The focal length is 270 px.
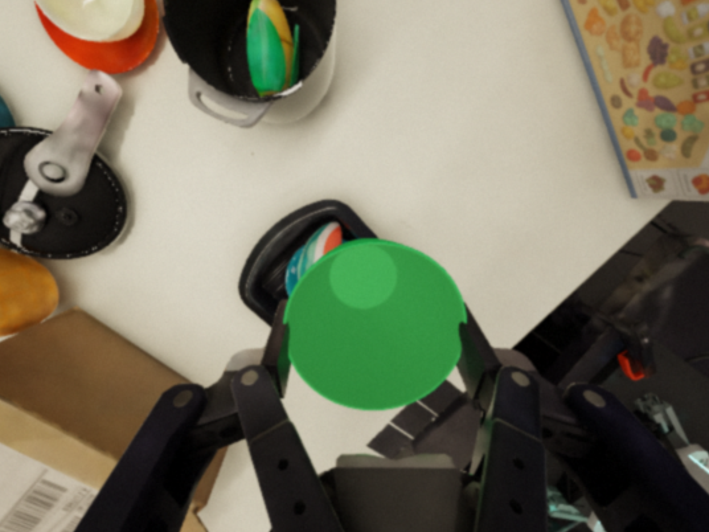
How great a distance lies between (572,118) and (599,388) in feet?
1.04

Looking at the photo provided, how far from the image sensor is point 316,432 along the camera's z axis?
1.258 ft

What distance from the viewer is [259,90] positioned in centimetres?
21.9

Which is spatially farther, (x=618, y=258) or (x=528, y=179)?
(x=618, y=258)

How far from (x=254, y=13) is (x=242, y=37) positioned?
0.166 ft

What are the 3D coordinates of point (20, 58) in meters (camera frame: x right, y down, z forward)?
(-0.306, -0.190, 0.217)

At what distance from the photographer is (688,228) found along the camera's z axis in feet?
4.04

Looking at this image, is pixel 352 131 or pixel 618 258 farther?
pixel 618 258

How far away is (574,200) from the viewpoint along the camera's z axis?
1.035ft

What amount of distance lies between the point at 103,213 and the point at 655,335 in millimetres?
678

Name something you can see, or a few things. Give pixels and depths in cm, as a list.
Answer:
- green cup [347, 310]: 18.8 cm
- green yellow toy food [277, 50]: 20.3 cm
- black round cookware [37, 199]: 22.4 cm

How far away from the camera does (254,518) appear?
424mm

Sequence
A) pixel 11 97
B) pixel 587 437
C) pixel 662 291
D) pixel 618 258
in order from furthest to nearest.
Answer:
pixel 618 258 > pixel 662 291 > pixel 11 97 > pixel 587 437

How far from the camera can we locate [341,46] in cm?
24.2

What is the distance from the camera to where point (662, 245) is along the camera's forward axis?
1.174 feet

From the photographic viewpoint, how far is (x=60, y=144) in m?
0.21

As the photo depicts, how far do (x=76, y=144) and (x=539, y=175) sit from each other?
45.9 centimetres

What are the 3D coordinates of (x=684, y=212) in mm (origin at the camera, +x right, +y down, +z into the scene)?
(1404, -240, 1204)
